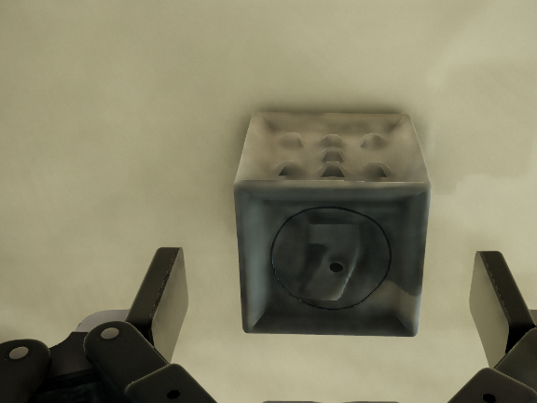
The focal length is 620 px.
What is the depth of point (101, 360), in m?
0.135
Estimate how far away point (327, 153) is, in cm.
19.4
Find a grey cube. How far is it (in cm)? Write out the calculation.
Position in the image: (336, 265)
Edges: (330, 334), (333, 113)
Apparent size = sqrt((333 - 330)^2 + (334 - 113)^2) = 221 px
Real size ≈ 7.5 cm
Distance from the camera = focal length * real size / apparent size = 620 * 7.5 / 221 = 21.0 cm
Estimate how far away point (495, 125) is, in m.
0.222
